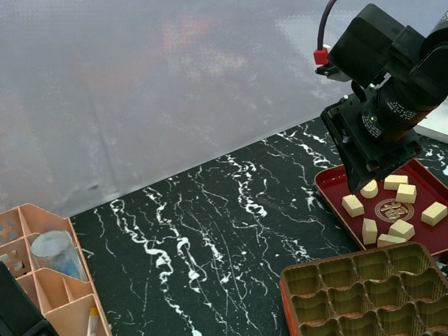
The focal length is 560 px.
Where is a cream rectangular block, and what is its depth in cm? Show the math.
Position in the image: (350, 205)
Opposite edges: (345, 196), (359, 215)
Apparent size = sqrt((359 - 345)**2 + (215 - 196)**2) = 24 px
Actual size ~ 3.6 cm
Distance from the camera = focal length * actual size / apparent size = 560 * 3.6 / 24 = 84.0 cm
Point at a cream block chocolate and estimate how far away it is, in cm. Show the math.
Position in the image: (427, 217)
Opposite edges: (424, 222), (444, 205)
Apparent size = sqrt((444 - 424)**2 + (222 - 205)**2) = 26 px
Actual size ~ 3.8 cm
Distance from the camera = focal length * actual size / apparent size = 560 * 3.8 / 26 = 81.8 cm
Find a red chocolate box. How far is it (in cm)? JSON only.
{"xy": [289, 321], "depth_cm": 65.2}
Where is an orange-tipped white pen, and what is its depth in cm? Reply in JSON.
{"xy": [93, 314], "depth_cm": 66.6}
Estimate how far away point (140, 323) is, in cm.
73.6
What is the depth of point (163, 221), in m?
0.90
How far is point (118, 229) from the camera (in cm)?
90.6
